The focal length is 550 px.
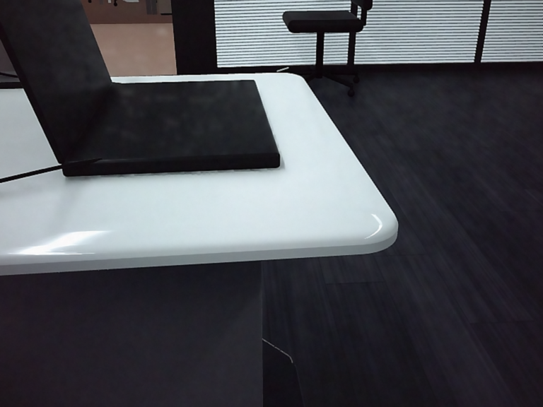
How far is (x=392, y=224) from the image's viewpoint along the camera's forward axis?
0.567 metres

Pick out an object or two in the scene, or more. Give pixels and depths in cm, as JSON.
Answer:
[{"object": "black rectangular slab", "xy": [137, 116], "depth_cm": 80.1}]

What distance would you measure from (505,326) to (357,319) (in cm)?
41.7

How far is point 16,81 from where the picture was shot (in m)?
1.019

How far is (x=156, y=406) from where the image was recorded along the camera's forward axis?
893 millimetres

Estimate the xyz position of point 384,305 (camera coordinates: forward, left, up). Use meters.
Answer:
(1.650, -0.340, -0.306)

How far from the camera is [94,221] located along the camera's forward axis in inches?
21.86

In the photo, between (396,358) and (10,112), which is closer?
(10,112)

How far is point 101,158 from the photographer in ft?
2.139

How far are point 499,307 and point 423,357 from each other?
35.2 centimetres

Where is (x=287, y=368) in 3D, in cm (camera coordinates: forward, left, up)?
(122.6, -3.5, -36.8)

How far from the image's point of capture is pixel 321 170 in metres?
0.673

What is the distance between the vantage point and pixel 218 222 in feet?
1.821

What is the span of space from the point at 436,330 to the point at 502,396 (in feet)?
0.853

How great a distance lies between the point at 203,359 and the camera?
2.820 feet

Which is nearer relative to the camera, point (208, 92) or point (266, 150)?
point (266, 150)

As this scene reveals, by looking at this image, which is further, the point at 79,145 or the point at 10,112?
the point at 10,112

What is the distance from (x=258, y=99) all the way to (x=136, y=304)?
14.49 inches
